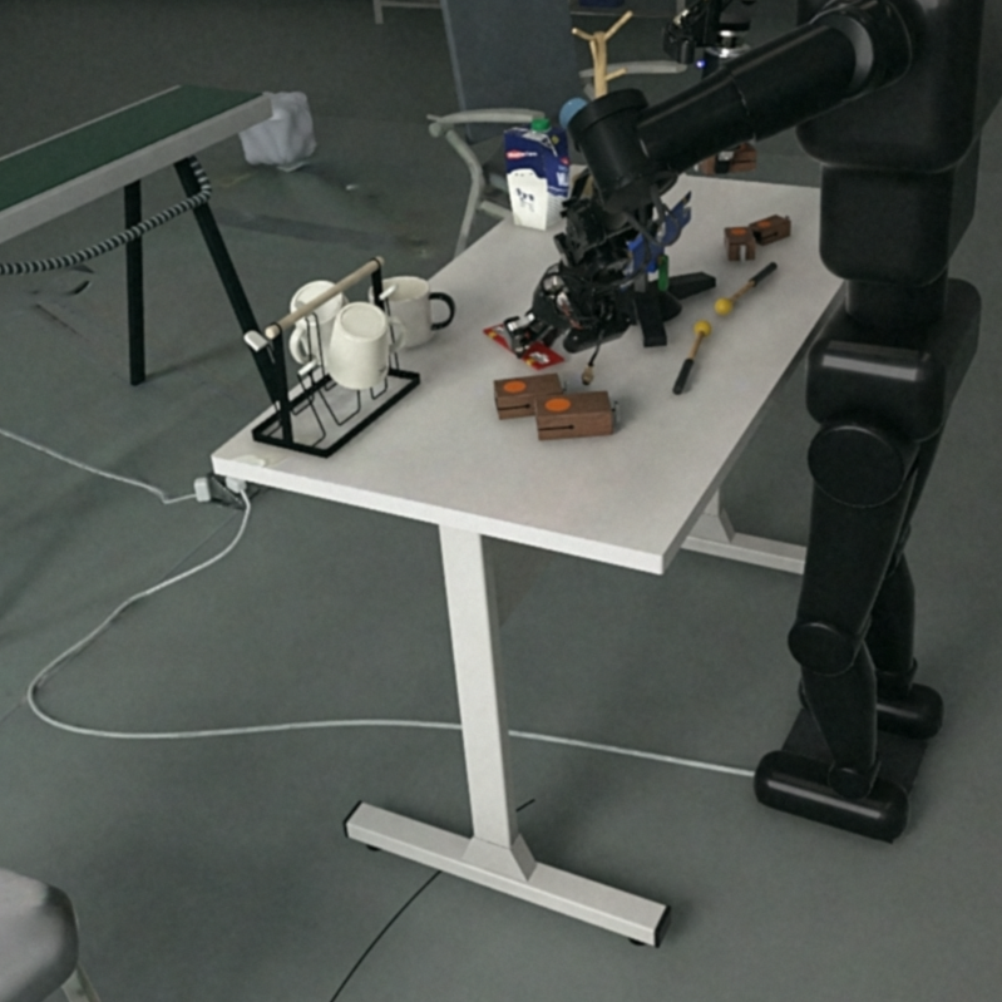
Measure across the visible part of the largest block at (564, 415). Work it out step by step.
Actual size ≈ 10.8 cm
Edge pixels: (535, 418), (619, 412)
Size in the image = √((619 - 535)² + (418 - 412)²) = 84 px
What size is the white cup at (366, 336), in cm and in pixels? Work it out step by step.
Actual size ≈ 11.1 cm
Edge pixels: (343, 386), (380, 308)
Size in the image = √((380 - 343)² + (386 - 308)²) = 86 px
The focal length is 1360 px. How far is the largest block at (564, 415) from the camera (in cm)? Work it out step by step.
Distance = focal length · actual size / size in the image = 1360 · 10.8 / 84 = 174.9 cm
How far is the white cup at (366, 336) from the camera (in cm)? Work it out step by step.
Distance = focal length · actual size / size in the image = 1360 · 11.1 / 86 = 175.5 cm
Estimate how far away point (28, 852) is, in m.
2.168
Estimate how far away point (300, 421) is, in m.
1.766
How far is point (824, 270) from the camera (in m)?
2.043
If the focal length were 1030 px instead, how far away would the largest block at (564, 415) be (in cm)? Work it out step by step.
Distance = focal length · actual size / size in the image = 1030 · 10.8 / 84 = 132.4 cm
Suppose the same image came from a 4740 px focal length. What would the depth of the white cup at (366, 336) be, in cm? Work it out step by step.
Distance = focal length · actual size / size in the image = 4740 · 11.1 / 86 = 611.8 cm
